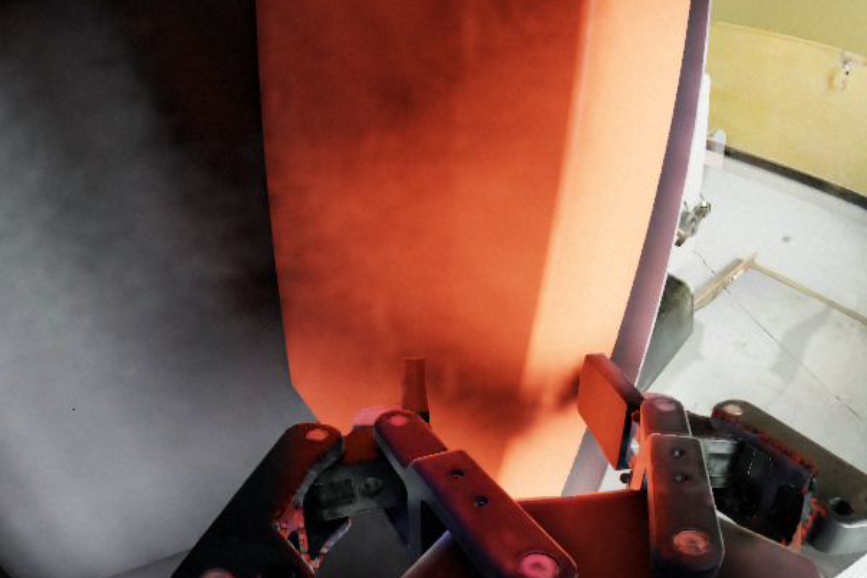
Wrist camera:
The along-axis distance from the fingertips to the spot at pixel 101,538 works out to one hundred fifteen millimetres.
The off-center distance of the spot at pixel 13,144 from the gripper centerline is two hundred twenty-nine millimetres to the left.
In the gripper's forward direction, the gap from the tips to the spot at pixel 13,144 measures sixty-eight millimetres.
Lining up the fingers on the spot at pixel 101,538 means moving them two hundred sixty-five millimetres to the left and one hundred ninety-eight millimetres down.
